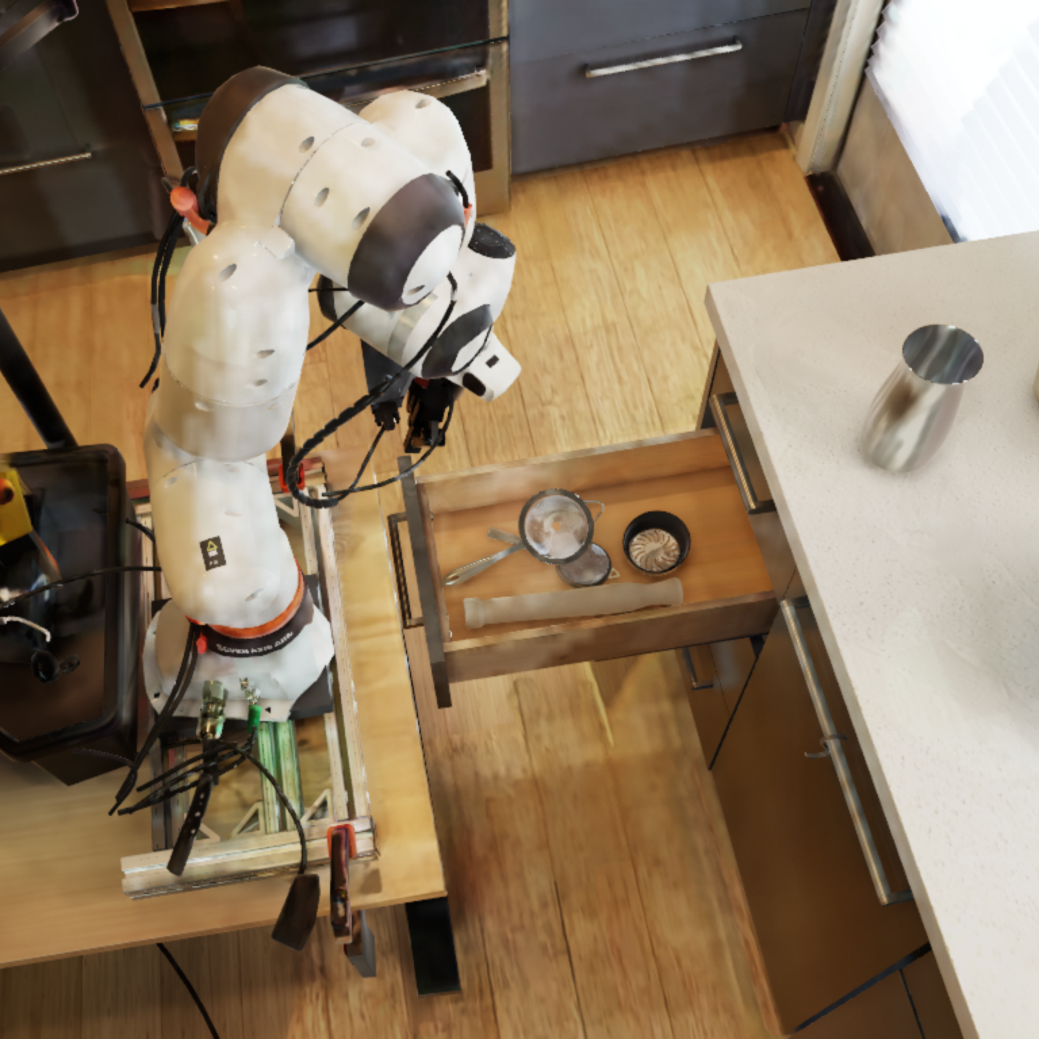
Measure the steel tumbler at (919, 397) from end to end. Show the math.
Actual size ≈ 16.8 cm
Edges: (884, 469), (955, 327)
Apparent size = sqrt((955 - 884)^2 + (469 - 327)^2) = 159 px
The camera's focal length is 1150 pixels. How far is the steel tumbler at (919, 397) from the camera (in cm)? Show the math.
Depth = focal length * actual size / apparent size = 1150 * 16.8 / 159 = 121.5 cm
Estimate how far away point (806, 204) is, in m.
2.691
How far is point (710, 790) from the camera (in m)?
2.018
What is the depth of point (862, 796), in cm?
121.2
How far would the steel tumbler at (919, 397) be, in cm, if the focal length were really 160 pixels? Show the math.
Depth = focal length * actual size / apparent size = 160 * 16.8 / 159 = 16.9 cm
